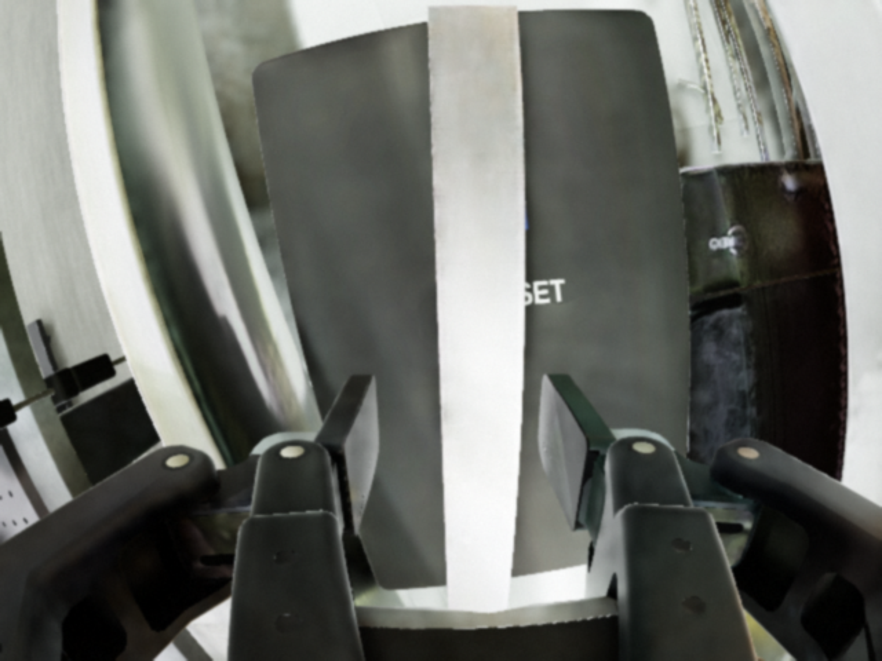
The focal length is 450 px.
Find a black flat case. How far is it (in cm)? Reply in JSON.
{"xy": [325, 98], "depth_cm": 11.6}
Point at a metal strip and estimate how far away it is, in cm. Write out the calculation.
Position in the image: (494, 296)
Edges: (437, 309), (524, 307)
Apparent span = √((524 − 437)² + (309 − 307)²) = 87 px
True span ≈ 2.5 cm
Depth = focal length × true span ÷ apparent span = 450 × 2.5 ÷ 87 = 12.9 cm
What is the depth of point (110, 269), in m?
0.10
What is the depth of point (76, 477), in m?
0.25
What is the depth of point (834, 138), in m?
0.07
